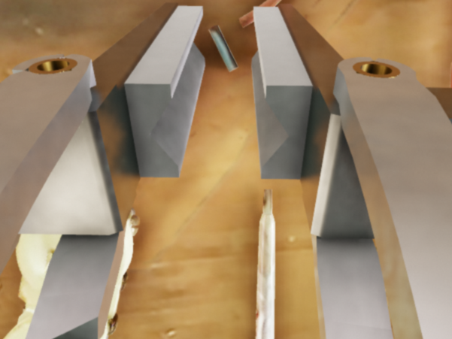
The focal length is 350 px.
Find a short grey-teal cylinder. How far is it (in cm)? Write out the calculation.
Location: (217, 40)
Endpoints: (212, 26), (233, 70)
Apparent size = √((233 − 212)² + (70 − 26)²) = 49 px
Real size ≈ 1.6 cm
Depth = focal length × real size ÷ apparent size = 350 × 1.6 ÷ 49 = 11.4 cm
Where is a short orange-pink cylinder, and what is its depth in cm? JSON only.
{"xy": [274, 2], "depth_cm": 11.5}
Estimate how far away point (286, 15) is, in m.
0.096
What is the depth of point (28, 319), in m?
0.113
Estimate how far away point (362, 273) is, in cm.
5.2
